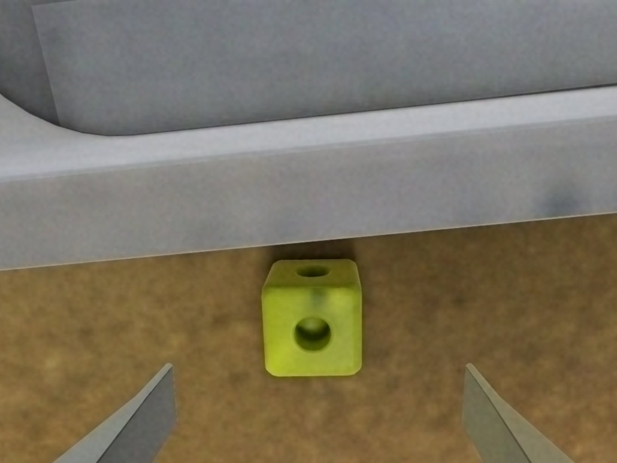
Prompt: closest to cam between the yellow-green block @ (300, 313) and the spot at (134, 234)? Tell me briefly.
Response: Closer: the spot at (134, 234)

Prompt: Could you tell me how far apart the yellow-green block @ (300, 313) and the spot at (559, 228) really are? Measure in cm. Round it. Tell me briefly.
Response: They're about 11 cm apart.

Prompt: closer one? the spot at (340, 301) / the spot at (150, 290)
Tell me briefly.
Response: That would be the spot at (340, 301).

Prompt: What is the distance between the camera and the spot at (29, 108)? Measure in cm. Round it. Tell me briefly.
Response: It's 16 cm away.

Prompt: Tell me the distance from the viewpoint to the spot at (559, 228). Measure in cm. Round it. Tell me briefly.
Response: Somewhere near 17 cm.

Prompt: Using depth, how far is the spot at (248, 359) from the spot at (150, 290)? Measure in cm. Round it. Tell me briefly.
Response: Looks like 5 cm.

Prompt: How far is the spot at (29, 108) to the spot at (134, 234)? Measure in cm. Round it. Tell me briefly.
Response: Straight line: 13 cm.

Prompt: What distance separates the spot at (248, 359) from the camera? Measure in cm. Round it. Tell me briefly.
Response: Its depth is about 19 cm.

